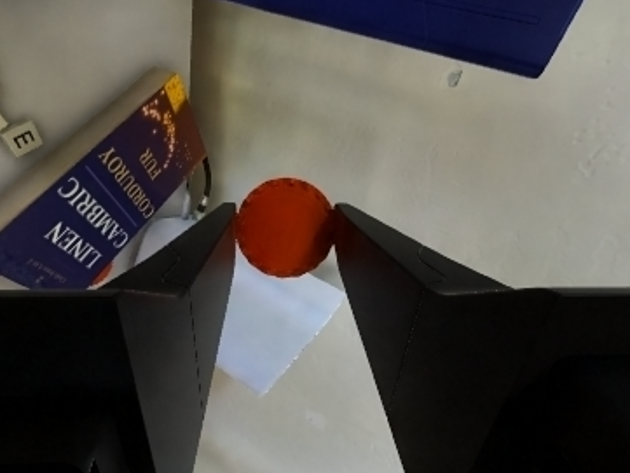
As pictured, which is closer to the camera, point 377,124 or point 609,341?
point 609,341

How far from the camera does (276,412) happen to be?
1.974 feet

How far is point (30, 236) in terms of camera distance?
20.5 cm

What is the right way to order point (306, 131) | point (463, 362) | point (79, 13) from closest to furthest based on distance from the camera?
point (463, 362) → point (79, 13) → point (306, 131)

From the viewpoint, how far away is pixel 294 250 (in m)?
0.112

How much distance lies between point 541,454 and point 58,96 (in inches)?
11.11

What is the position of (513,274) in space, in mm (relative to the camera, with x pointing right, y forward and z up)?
(167, 337, -27)

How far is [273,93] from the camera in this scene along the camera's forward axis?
336 mm

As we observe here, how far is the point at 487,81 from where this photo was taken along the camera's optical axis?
0.269 metres

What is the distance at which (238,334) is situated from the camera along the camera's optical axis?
12.62 inches

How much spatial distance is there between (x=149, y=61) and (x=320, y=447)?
593 mm

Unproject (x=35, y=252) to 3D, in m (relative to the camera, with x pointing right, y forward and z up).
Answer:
(-0.194, 0.214, -0.009)

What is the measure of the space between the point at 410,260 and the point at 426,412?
0.027m

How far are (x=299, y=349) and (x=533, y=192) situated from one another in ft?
0.746

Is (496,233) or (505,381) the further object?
(496,233)

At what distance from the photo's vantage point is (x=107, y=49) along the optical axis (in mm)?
217

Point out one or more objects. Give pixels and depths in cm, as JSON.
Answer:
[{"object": "red chip", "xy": [287, 231], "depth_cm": 11.0}, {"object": "purple paperback book", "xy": [88, 217], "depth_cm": 24.1}]

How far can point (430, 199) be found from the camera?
33.1 cm
